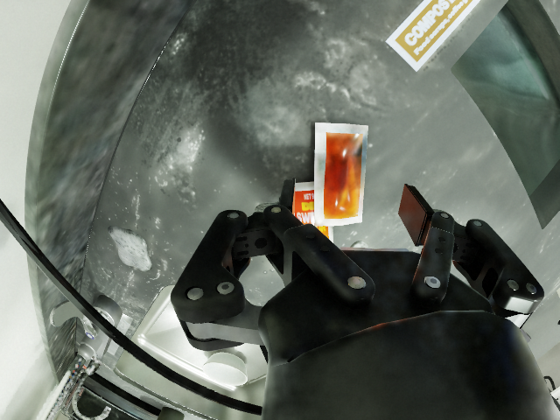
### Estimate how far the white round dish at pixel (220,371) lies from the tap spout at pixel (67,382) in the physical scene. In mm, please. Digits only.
434

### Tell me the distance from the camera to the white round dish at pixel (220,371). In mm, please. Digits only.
623

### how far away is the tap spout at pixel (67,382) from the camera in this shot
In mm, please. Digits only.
263

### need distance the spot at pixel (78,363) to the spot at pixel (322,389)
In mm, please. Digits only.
488

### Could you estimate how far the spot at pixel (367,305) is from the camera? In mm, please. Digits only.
73

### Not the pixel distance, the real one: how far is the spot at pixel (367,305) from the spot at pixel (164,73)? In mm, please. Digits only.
213

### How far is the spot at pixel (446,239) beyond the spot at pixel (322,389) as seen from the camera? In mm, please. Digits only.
53

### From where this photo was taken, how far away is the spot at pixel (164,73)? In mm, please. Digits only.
182

